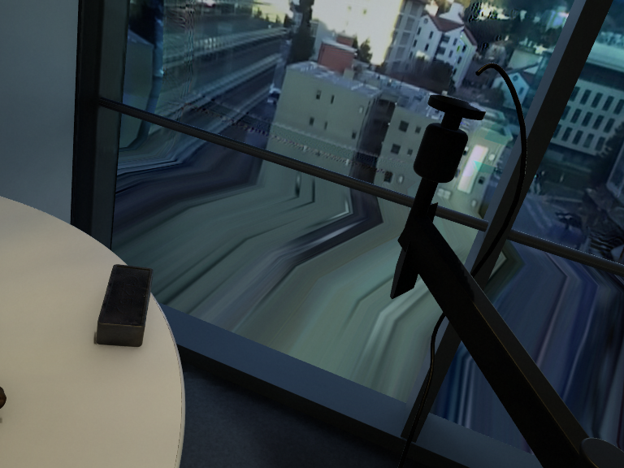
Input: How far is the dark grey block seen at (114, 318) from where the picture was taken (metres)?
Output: Close to 0.559 meters.
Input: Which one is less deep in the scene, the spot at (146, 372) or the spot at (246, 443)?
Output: I'd say the spot at (146, 372).
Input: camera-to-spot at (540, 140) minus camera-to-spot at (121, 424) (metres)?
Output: My estimate is 1.024 meters.
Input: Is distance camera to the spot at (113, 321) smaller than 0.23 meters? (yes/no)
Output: No
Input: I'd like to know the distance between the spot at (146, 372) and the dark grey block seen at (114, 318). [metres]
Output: Estimated: 0.070 meters.
